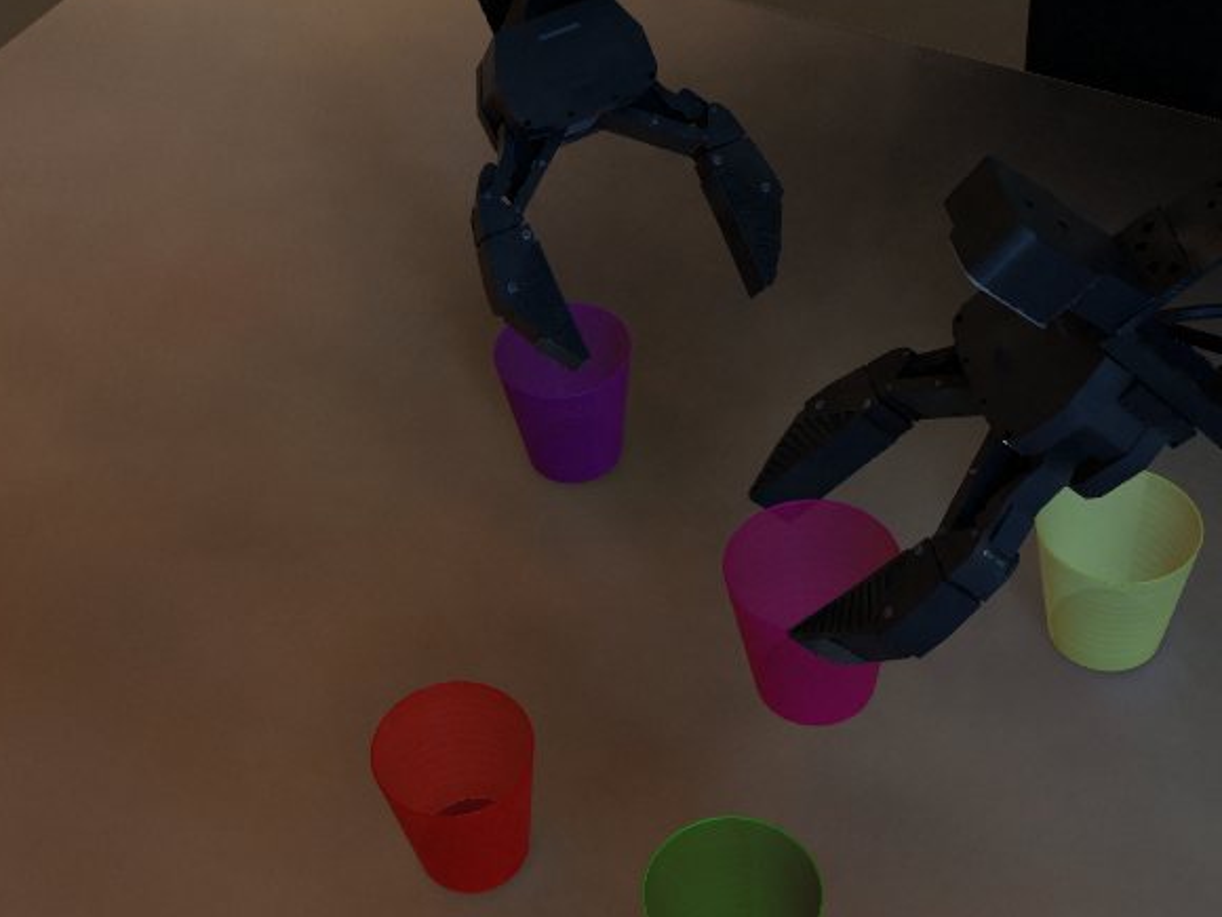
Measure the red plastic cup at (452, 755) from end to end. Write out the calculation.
True size ≈ 9.9 cm
Endpoints: (452, 681), (452, 889)
Size in the image = 889 - 681 = 208 px
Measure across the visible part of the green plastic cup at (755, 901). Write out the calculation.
True size ≈ 7.7 cm
Endpoints: (642, 901), (823, 901)
Size in the image = 823 - 642 = 181 px
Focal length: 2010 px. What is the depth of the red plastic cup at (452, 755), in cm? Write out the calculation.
Distance from the camera = focal length · true size / size in the image = 2010 · 9.9 / 208 = 95.7 cm
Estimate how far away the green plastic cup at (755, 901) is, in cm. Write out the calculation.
Distance from the camera = focal length · true size / size in the image = 2010 · 7.7 / 181 = 85.5 cm
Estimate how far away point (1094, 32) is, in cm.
140.2
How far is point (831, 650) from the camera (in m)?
0.829
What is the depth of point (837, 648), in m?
0.823
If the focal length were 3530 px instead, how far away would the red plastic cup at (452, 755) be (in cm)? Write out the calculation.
Distance from the camera = focal length · true size / size in the image = 3530 · 9.9 / 208 = 168.0 cm
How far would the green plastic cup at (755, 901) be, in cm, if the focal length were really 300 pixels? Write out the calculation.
Distance from the camera = focal length · true size / size in the image = 300 · 7.7 / 181 = 12.8 cm
